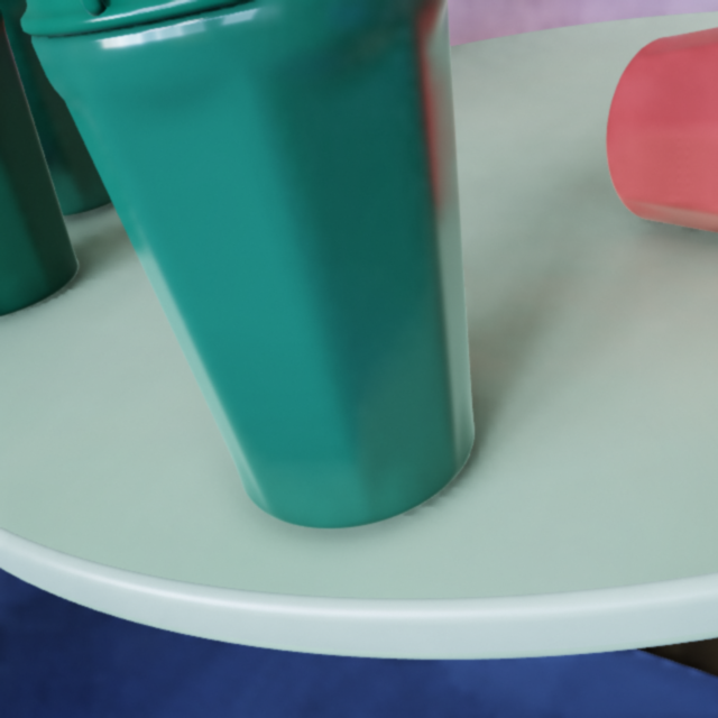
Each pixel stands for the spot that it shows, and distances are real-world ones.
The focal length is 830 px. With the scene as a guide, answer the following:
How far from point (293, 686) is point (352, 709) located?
38 millimetres

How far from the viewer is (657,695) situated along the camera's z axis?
423mm

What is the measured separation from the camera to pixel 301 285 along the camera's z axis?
0.165m

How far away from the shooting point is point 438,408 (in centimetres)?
19.7

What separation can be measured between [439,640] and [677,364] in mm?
111

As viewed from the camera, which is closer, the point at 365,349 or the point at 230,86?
the point at 230,86

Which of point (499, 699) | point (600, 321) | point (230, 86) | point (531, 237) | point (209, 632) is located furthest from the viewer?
point (499, 699)

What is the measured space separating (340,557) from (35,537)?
91 millimetres

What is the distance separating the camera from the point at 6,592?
491mm

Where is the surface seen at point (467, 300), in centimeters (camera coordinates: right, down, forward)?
(3.9, -2.1, 30.1)

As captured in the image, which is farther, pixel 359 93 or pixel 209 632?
pixel 209 632

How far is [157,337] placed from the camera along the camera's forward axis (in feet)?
1.072

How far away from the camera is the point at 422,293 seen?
0.179m

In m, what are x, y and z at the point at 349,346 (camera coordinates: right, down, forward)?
(-0.002, -0.003, 0.176)

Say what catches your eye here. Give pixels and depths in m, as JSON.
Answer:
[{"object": "green tumbler", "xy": [311, 185], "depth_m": 0.155}]

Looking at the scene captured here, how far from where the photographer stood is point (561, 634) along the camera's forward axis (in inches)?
7.06

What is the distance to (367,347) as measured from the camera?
0.178 m

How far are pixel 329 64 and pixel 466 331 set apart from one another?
0.088 metres
